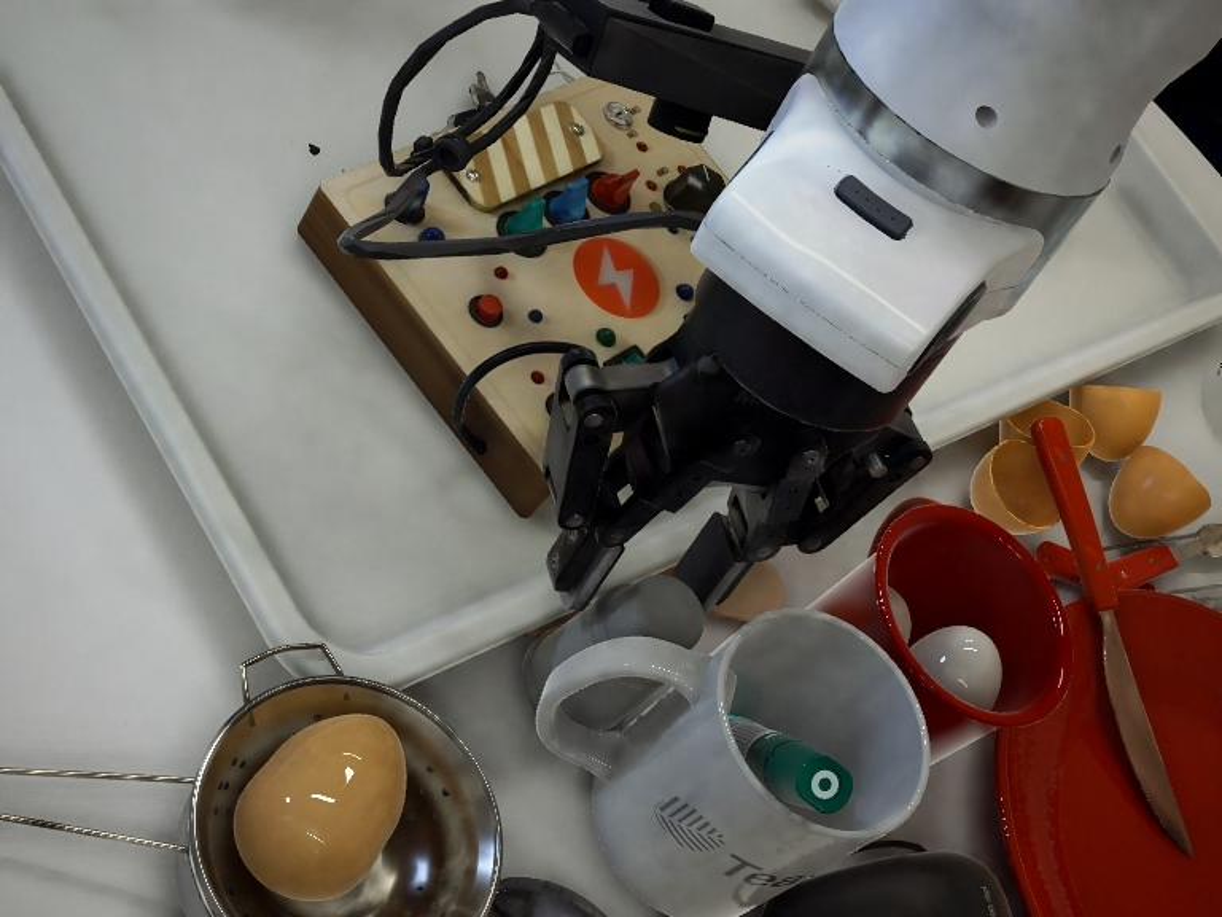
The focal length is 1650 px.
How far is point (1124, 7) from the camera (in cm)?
38.6
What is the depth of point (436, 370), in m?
0.633
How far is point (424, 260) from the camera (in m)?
0.640
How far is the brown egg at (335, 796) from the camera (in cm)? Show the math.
Real size ≈ 6.0 cm
Edge pixels: (259, 881), (394, 732)
Apparent size = sqrt((394 - 259)^2 + (881 - 732)^2) = 201 px
Depth = focal length * real size / apparent size = 1650 * 6.0 / 201 = 49.3 cm
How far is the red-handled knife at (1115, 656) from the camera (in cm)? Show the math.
Real size ≈ 19.4 cm
Edge pixels: (1044, 417), (1169, 837)
Apparent size = sqrt((1169 - 1044)^2 + (837 - 417)^2) = 438 px
Depth = focal length * real size / apparent size = 1650 * 19.4 / 438 = 73.1 cm
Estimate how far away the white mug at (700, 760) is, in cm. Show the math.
Real size ≈ 11.9 cm
Edge pixels: (595, 820), (887, 656)
Apparent size = sqrt((887 - 595)^2 + (820 - 656)^2) = 335 px
Depth = focal length * real size / apparent size = 1650 * 11.9 / 335 = 58.6 cm
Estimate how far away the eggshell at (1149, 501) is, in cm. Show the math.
Real size ≈ 4.3 cm
Edge pixels: (1121, 530), (1185, 467)
Apparent size = sqrt((1185 - 1121)^2 + (530 - 467)^2) = 90 px
Depth = focal length * real size / apparent size = 1650 * 4.3 / 90 = 78.8 cm
